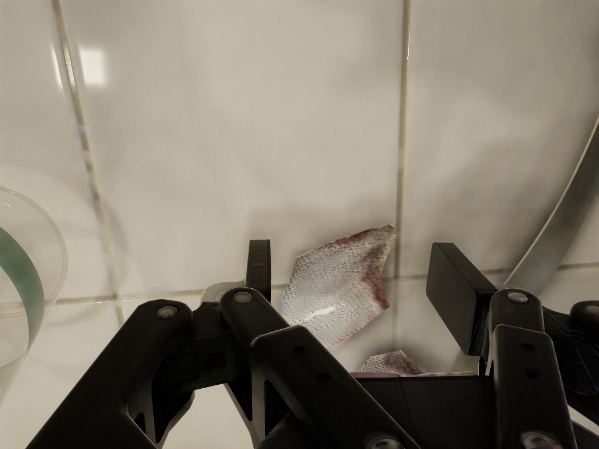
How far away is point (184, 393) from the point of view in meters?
0.12

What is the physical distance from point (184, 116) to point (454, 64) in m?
0.09

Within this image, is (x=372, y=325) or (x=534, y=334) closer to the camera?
(x=534, y=334)

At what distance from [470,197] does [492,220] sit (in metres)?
0.01

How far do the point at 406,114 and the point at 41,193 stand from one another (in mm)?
133

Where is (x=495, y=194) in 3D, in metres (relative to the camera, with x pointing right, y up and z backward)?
(0.075, 0.012, -0.183)

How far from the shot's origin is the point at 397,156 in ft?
0.57

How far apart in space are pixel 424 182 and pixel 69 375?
0.16 meters

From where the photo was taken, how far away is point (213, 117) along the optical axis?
0.544 feet

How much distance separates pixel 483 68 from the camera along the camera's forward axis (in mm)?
166

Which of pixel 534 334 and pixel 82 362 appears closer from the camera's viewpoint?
pixel 534 334

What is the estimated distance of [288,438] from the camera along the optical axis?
0.08 m

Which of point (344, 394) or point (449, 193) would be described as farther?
point (449, 193)

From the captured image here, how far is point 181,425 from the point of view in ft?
0.70

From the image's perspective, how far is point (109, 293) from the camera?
0.19 meters

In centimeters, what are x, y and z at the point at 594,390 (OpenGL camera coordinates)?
(7.5, -4.3, -12.2)

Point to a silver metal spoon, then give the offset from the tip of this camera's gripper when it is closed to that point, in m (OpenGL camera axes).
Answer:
[550, 247], offset (0.075, 0.004, -0.004)

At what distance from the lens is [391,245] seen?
0.16 m
